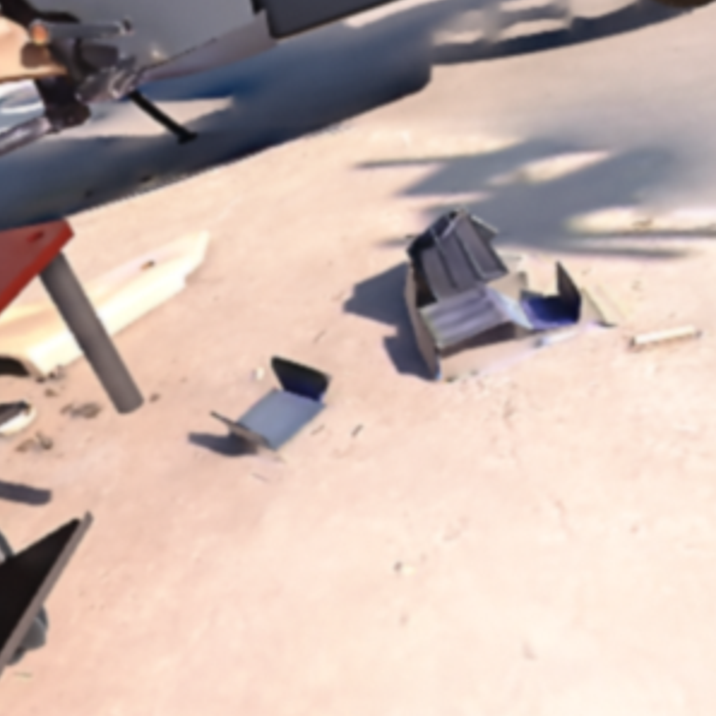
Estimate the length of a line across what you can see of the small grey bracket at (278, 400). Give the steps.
Actual size ≈ 8.6 cm
Opposite edges: (240, 435), (314, 369)
Size in pixels = √((314 - 240)² + (435 - 369)²) = 99 px
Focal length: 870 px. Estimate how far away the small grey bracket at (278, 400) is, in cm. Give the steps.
Distance = focal length × actual size / size in pixels = 870 × 8.6 / 99 = 75.6 cm
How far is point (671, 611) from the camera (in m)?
0.50
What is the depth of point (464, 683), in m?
0.50
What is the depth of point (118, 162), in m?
1.48
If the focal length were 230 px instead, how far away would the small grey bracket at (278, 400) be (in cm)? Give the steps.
Distance = focal length × actual size / size in pixels = 230 × 8.6 / 99 = 20.0 cm
